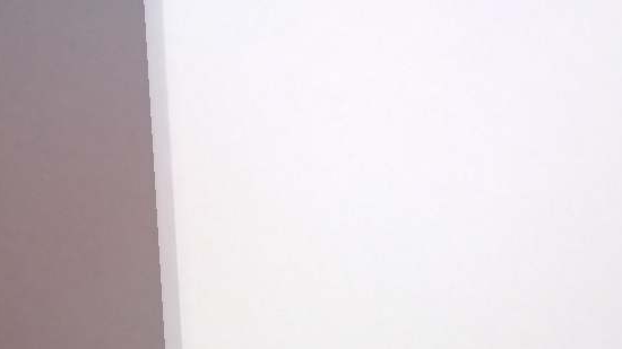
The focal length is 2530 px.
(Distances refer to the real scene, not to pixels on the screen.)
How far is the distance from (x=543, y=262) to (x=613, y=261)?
0.091 feet

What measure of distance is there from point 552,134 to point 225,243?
10.1cm

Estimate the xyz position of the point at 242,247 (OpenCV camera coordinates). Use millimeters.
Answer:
(-11, 12, 418)

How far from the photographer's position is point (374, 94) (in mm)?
443

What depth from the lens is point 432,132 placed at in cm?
45.9

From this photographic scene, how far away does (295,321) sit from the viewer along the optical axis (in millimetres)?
432

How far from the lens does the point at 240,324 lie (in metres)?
0.42

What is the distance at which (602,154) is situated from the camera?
0.51 m

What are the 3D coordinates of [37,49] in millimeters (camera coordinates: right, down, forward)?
(-45, -20, 412)

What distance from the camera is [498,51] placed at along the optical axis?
1.552 feet

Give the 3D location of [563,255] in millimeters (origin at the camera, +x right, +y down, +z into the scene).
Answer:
(50, 16, 502)

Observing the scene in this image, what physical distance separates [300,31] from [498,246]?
0.259 feet

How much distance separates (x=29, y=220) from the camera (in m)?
0.42

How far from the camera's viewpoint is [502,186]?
18.91 inches

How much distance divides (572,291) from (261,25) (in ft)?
0.39

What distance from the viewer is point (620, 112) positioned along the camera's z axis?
1.682 feet
